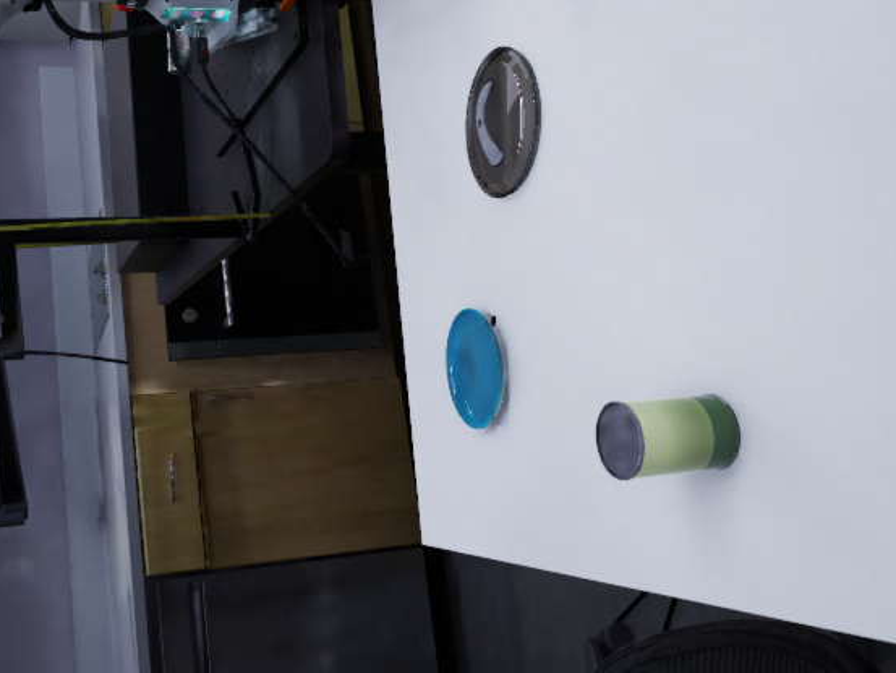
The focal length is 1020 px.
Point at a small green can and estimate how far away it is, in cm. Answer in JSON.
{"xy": [639, 453], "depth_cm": 53.0}
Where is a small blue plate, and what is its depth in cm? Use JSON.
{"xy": [480, 365], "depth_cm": 83.3}
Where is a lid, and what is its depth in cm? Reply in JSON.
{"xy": [493, 109], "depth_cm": 76.9}
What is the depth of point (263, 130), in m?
1.315
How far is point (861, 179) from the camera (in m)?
0.462
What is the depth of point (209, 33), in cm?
134.6
